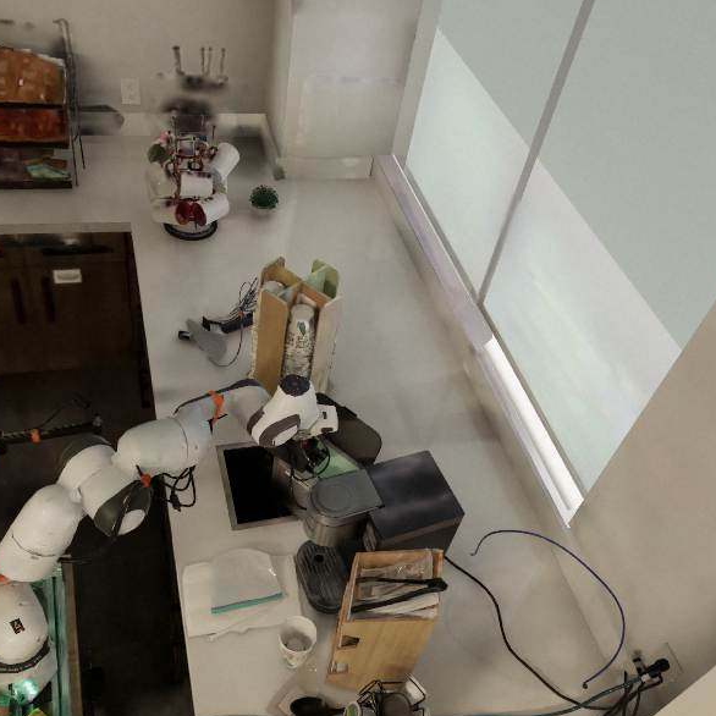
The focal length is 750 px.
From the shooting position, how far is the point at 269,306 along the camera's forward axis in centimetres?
201.9

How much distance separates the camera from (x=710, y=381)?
150.9 centimetres

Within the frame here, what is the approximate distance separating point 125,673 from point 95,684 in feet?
0.315

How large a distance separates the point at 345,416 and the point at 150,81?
1947mm

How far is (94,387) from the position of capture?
337.9cm

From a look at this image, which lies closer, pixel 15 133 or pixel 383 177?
pixel 15 133

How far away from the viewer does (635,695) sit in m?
1.764

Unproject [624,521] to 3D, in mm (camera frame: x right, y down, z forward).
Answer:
(656, 401, 1817)

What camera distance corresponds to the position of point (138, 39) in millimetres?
3006

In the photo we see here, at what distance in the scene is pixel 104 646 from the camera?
2594 mm

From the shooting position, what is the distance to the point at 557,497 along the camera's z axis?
2121mm

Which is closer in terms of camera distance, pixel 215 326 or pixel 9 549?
pixel 9 549

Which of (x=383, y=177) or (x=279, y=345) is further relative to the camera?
(x=383, y=177)

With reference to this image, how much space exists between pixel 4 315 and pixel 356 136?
5.290 feet

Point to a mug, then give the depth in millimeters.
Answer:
(215, 203), 2749 millimeters

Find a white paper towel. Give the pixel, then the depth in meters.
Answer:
[285, 610], 1.869 meters

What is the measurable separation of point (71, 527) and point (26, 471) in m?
1.801

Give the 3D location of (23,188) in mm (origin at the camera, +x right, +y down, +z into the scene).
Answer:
(-1268, -642, 2883)

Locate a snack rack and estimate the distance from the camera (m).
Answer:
(26, 120), 2.808 m

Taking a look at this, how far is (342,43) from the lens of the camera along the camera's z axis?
9.408ft
